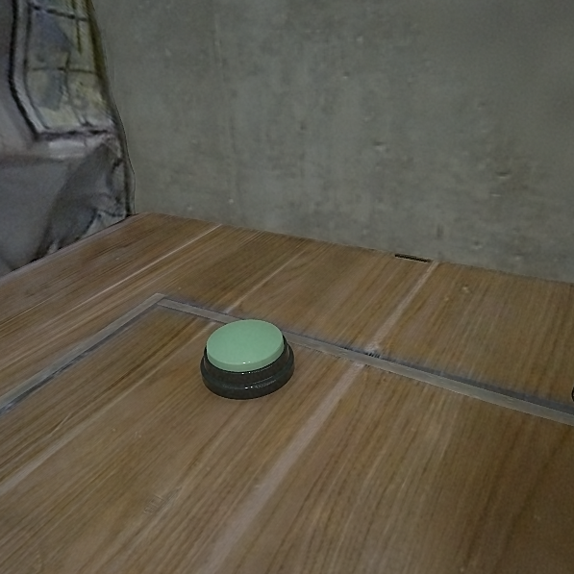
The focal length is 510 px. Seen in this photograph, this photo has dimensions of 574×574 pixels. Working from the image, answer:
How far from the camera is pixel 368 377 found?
457mm

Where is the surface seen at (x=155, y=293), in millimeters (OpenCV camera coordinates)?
(-161, 8, 624)

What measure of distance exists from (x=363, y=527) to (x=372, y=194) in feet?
1.448

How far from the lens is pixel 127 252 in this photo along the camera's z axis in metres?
0.740

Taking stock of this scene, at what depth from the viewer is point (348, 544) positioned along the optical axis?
1.042 ft

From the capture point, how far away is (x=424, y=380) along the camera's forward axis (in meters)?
0.448

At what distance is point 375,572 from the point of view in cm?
30.1

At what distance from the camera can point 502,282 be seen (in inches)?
23.11

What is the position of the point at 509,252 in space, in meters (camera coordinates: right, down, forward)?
(0.265, -0.041, 0.608)

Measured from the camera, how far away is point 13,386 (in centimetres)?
48.2

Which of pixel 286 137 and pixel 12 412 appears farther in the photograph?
pixel 286 137

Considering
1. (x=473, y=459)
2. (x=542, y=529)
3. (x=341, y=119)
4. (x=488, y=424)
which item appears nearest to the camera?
(x=542, y=529)

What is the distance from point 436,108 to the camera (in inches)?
22.81

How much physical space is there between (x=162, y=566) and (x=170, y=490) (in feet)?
0.187

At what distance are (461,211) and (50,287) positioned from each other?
0.526 meters

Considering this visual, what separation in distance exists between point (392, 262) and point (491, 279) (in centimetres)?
12.0

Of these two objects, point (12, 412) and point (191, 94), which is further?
point (191, 94)

